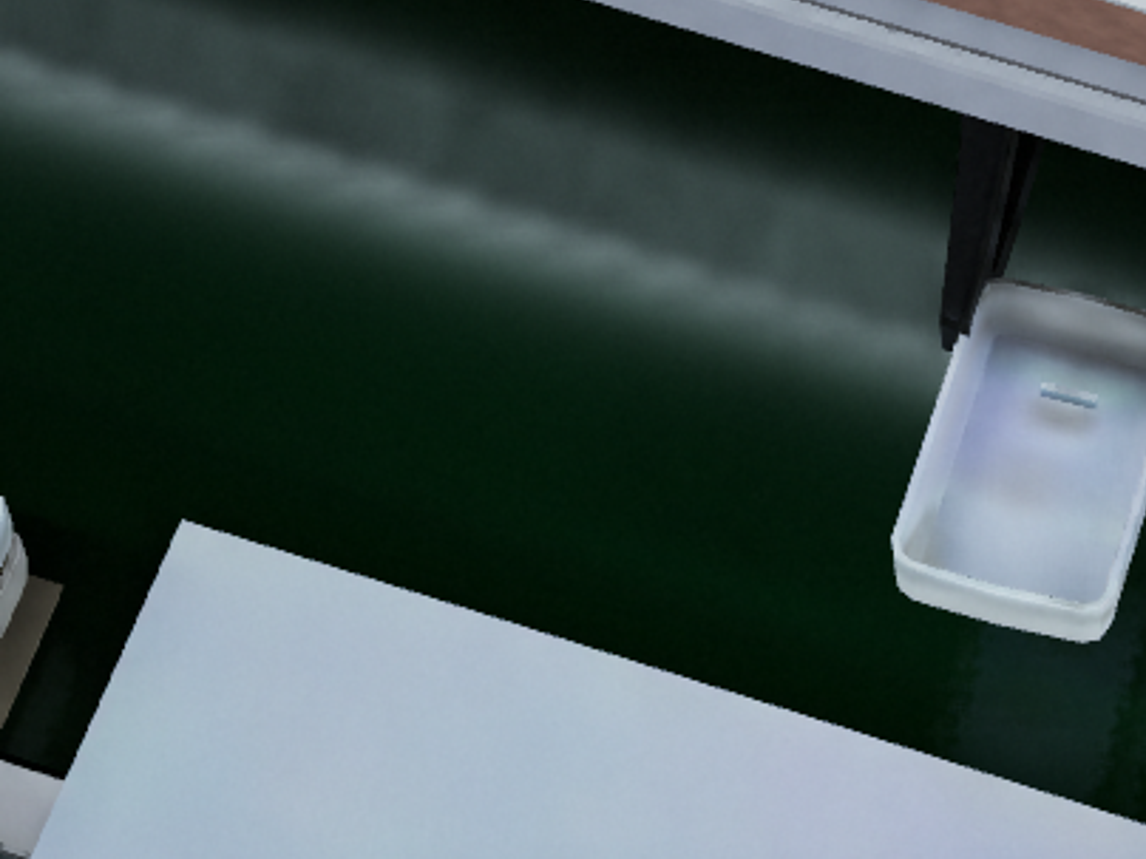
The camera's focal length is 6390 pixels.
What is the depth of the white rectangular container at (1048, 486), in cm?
114.6
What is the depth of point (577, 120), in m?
1.195
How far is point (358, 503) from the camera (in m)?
1.162
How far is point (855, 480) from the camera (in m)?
1.164
